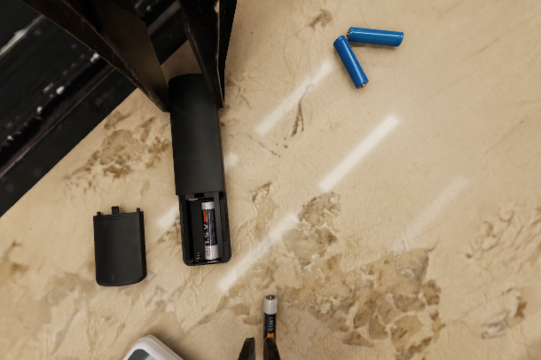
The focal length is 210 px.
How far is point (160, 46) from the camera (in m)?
0.19
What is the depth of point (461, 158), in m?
0.17
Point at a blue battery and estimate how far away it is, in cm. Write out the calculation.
Position in the image: (368, 37)
Endpoints: (346, 34), (402, 39)
Apparent span = sqrt((402 - 346)**2 + (39 - 34)**2) = 56 px
True span ~ 4.4 cm
Depth = focal length * true span / apparent span = 210 * 4.4 / 56 = 16.5 cm
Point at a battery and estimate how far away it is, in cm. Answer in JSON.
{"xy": [267, 309], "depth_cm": 15.7}
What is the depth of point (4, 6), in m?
0.18
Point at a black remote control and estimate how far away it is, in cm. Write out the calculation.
Position in the image: (190, 118)
Endpoints: (190, 73), (207, 264)
Apparent span = sqrt((207 - 190)**2 + (264 - 73)**2) = 192 px
True span ~ 15.2 cm
Depth = focal length * true span / apparent span = 210 * 15.2 / 192 = 16.6 cm
